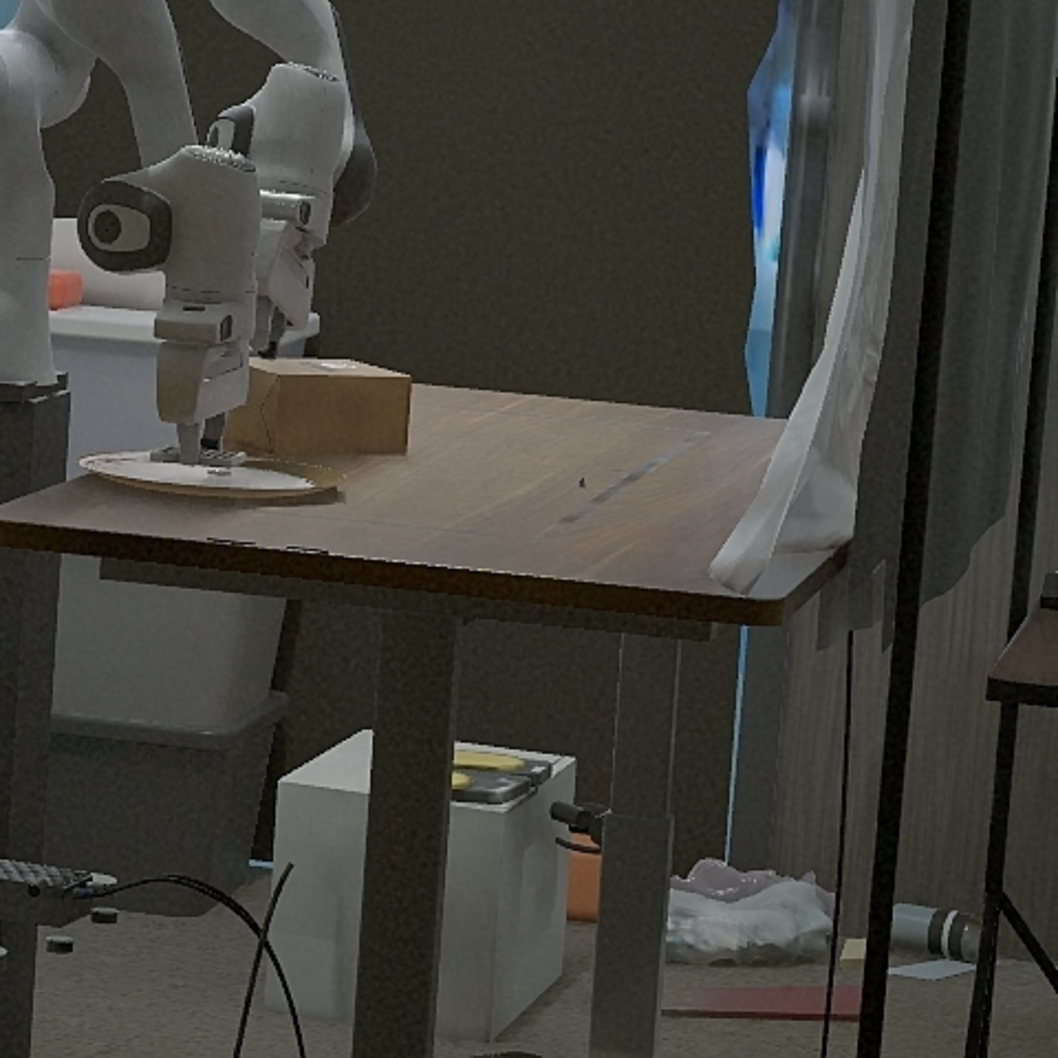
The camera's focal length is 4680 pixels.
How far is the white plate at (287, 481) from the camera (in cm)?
462.6
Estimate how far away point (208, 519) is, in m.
4.29
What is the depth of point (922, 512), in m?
4.16
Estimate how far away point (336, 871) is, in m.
6.03
